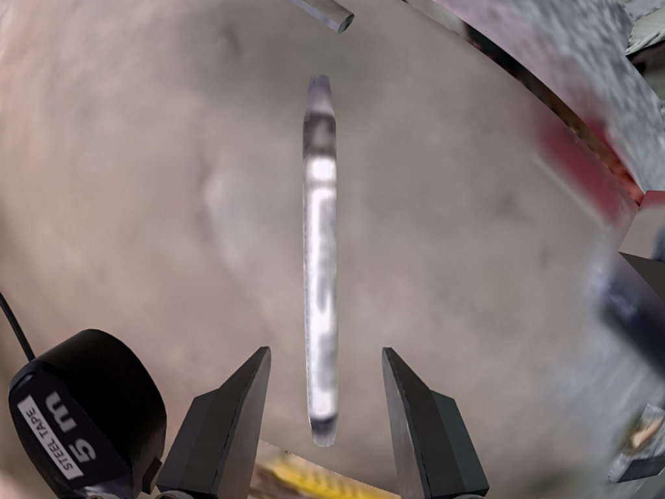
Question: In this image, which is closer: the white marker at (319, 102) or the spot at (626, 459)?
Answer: the white marker at (319, 102)

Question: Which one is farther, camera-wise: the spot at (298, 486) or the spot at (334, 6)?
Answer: the spot at (298, 486)

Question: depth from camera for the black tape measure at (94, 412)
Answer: approx. 3.2 in

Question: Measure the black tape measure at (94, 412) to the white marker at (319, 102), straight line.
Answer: approx. 4.7 in

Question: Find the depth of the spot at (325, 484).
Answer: approx. 4.5 in

